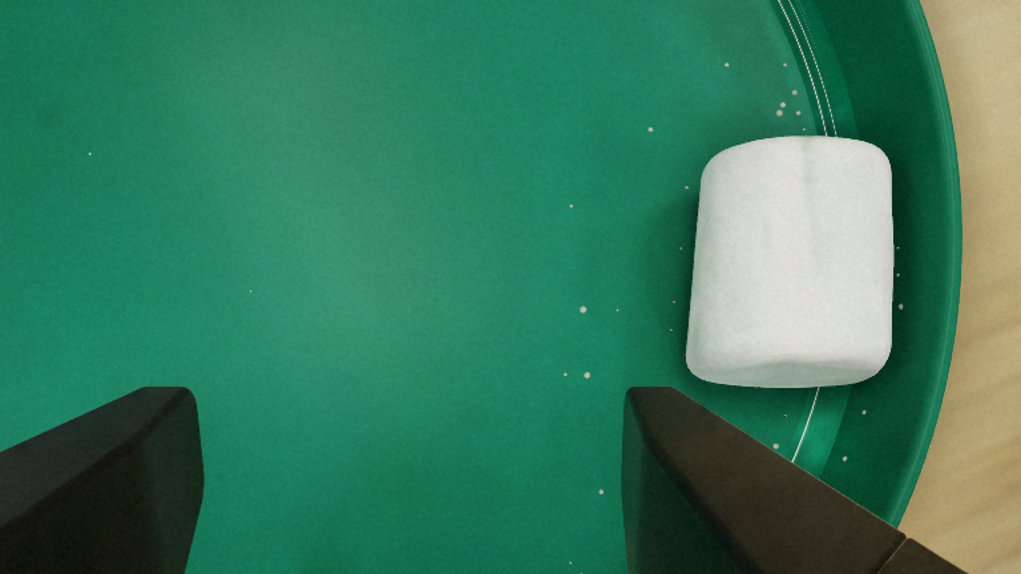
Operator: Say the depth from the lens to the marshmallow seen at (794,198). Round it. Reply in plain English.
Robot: Maybe 15cm.
